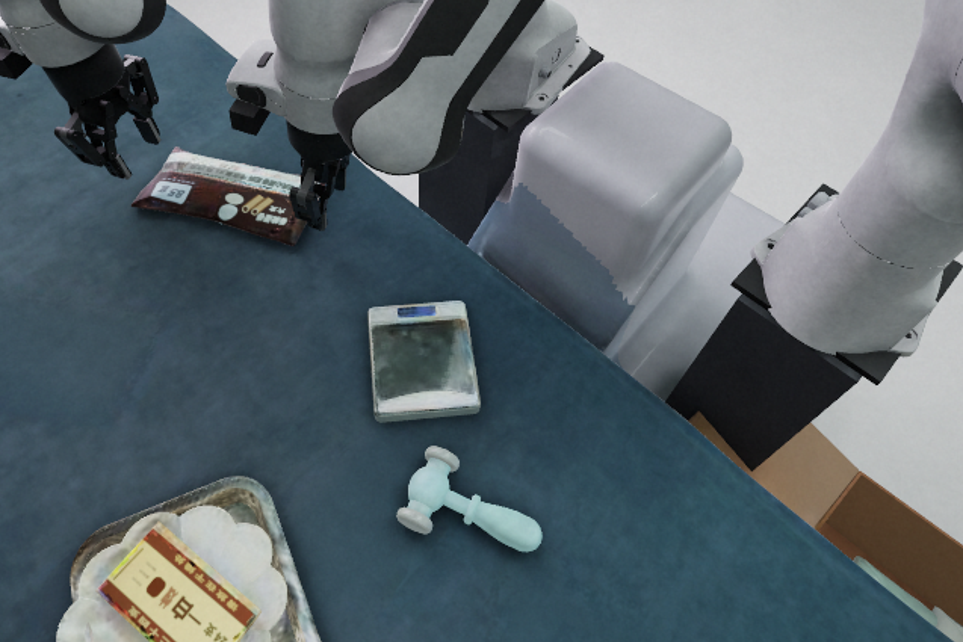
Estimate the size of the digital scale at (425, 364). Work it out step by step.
Real size ≈ 10.4 cm
Edge pixels: (370, 365), (473, 357)
Size in the image = √((473 - 370)² + (365 - 357)²) = 103 px
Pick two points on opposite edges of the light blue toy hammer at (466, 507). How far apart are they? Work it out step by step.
Real size ≈ 12.4 cm
Edge pixels: (410, 480), (539, 544)
Size in the image = √((539 - 410)² + (544 - 480)²) = 144 px
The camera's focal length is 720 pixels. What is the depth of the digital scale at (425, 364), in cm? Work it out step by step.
Distance from the camera = focal length × real size / size in the image = 720 × 10.4 / 103 = 72.7 cm
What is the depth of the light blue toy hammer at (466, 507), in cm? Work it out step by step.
Distance from the camera = focal length × real size / size in the image = 720 × 12.4 / 144 = 62.0 cm
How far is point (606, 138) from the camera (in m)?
0.886
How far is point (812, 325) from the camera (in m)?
0.741
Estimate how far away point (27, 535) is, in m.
0.650
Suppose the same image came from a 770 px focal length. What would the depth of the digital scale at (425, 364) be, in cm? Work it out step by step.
Distance from the camera = focal length × real size / size in the image = 770 × 10.4 / 103 = 77.7 cm
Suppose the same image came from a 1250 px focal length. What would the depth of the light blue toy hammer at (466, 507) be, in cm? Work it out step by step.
Distance from the camera = focal length × real size / size in the image = 1250 × 12.4 / 144 = 107.6 cm
